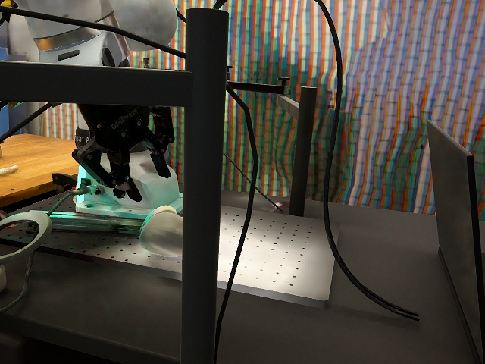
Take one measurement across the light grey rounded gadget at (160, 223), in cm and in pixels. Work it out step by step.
Real size ~ 7.7 cm
Edges: (160, 206), (160, 255)
Apparent size = 255 - 206 = 49 px
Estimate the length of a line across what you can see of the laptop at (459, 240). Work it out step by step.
Real size ~ 25.5 cm
Edges: (451, 137), (469, 350)
Apparent size = sqrt((469 - 451)**2 + (350 - 137)**2) = 214 px
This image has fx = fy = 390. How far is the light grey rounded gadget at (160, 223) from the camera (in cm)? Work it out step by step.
Distance = focal length * real size / apparent size = 390 * 7.7 / 49 = 61.3 cm
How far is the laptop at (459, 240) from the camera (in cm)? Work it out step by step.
Distance = focal length * real size / apparent size = 390 * 25.5 / 214 = 46.5 cm
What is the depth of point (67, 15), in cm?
37.3
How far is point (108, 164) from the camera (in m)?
0.691
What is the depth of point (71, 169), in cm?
113.5
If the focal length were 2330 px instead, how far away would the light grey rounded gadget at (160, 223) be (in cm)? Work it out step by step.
Distance = focal length * real size / apparent size = 2330 * 7.7 / 49 = 366.1 cm
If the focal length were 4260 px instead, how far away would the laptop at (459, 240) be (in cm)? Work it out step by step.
Distance = focal length * real size / apparent size = 4260 * 25.5 / 214 = 507.6 cm
